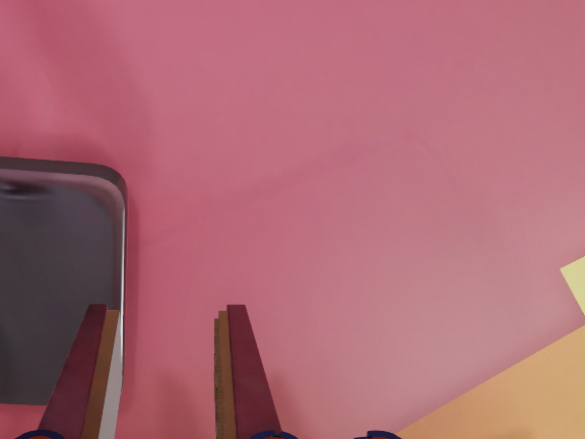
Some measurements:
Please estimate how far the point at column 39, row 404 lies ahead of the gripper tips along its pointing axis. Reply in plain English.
It's 3.8 cm.
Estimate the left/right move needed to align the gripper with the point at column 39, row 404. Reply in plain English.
4.0 cm left or so.
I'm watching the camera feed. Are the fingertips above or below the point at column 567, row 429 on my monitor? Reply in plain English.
In the 2D image, the fingertips are above the point at column 567, row 429.
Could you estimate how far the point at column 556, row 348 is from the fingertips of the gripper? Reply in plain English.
About 12.6 cm from the point at column 556, row 348.
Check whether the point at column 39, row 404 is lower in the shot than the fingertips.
Yes.
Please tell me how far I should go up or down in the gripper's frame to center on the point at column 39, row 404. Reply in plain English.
4.2 cm down.
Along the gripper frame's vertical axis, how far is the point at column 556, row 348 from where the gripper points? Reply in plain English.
Move 2.6 cm down.
